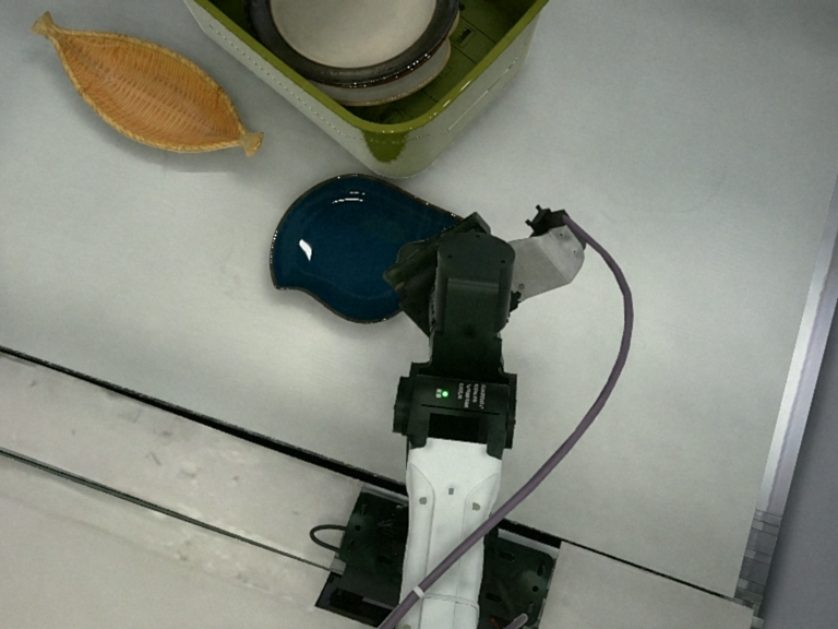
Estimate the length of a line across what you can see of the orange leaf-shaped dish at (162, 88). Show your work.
Physical size ≈ 11.1 cm
Opposite edges: (122, 134), (165, 47)
Size in pixels = √((165 - 122)² + (134 - 47)²) = 97 px
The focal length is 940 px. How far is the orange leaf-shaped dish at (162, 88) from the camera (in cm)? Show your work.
Depth = focal length × physical size / size in pixels = 940 × 11.1 / 97 = 107.6 cm
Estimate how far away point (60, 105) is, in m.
1.061
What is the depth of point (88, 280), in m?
1.008
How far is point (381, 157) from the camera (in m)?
0.954
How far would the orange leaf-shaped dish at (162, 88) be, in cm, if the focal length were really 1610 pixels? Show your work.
Depth = focal length × physical size / size in pixels = 1610 × 11.1 / 97 = 184.2 cm
